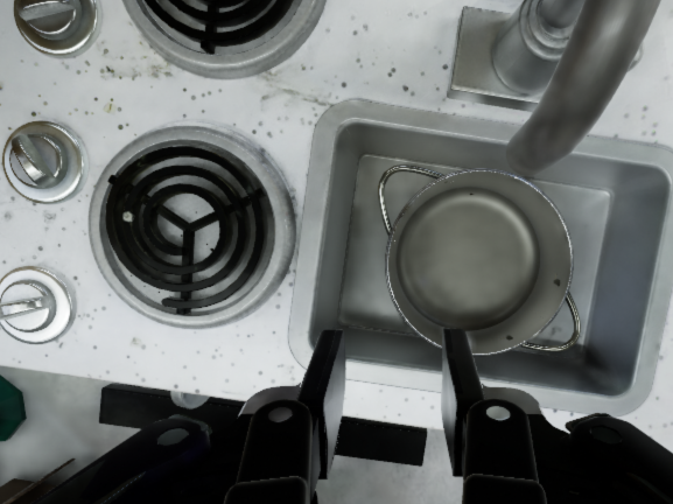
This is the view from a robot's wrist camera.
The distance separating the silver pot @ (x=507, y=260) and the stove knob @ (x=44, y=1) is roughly 35.2 centimetres.
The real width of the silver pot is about 13.2 centimetres.
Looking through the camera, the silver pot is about 38.6 centimetres away.
